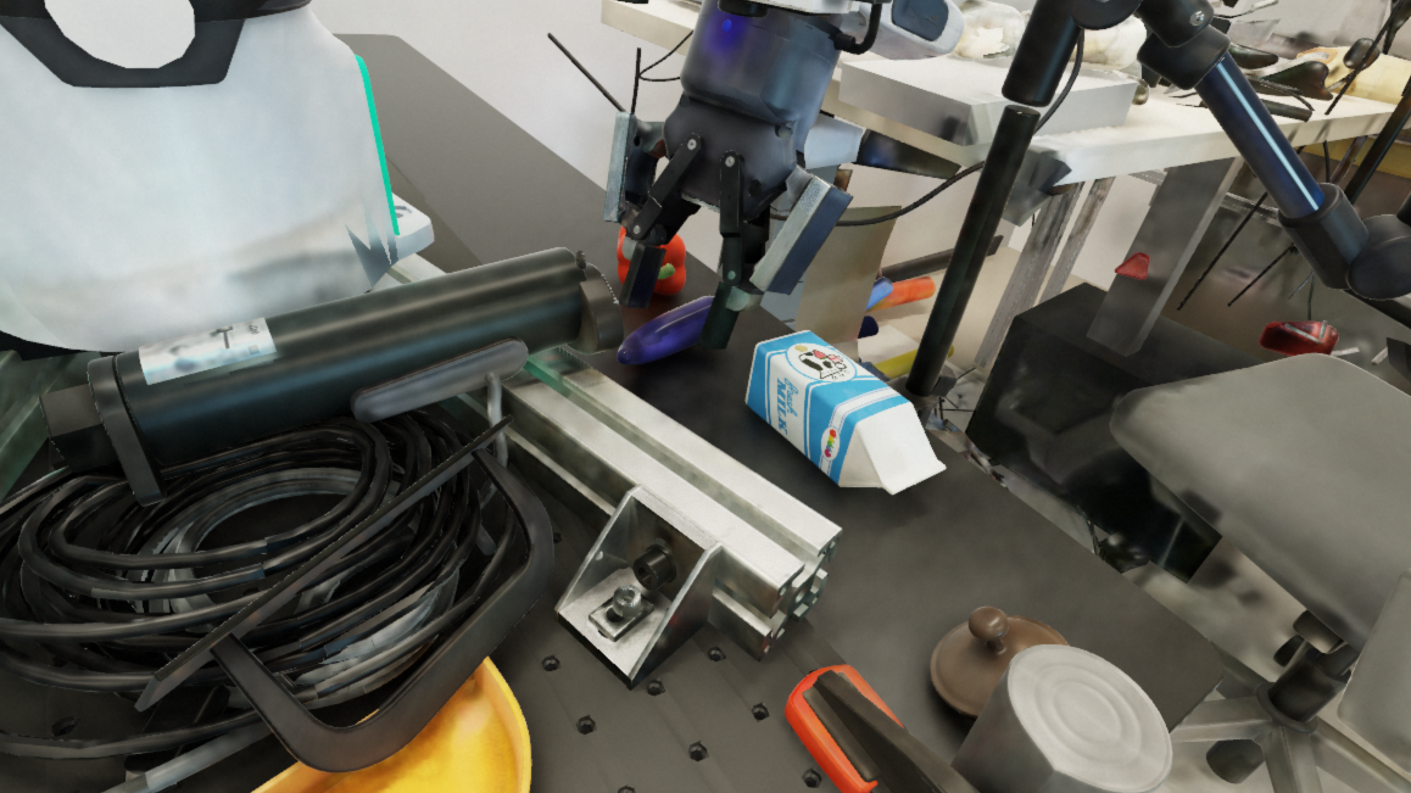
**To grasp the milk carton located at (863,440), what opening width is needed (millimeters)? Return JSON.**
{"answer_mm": 53}

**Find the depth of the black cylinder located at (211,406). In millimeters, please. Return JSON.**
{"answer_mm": 240}

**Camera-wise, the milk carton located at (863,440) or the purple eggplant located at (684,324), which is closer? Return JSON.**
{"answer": "milk carton"}

